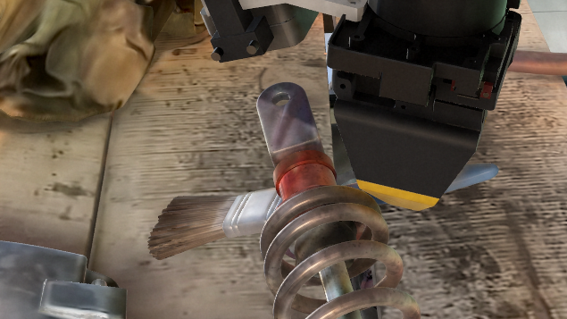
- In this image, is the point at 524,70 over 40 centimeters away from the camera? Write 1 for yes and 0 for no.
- 1
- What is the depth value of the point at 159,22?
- approx. 85.8 centimeters
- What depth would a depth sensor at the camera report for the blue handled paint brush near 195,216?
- approx. 64.9 centimeters
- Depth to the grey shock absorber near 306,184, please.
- approx. 58.9 centimeters
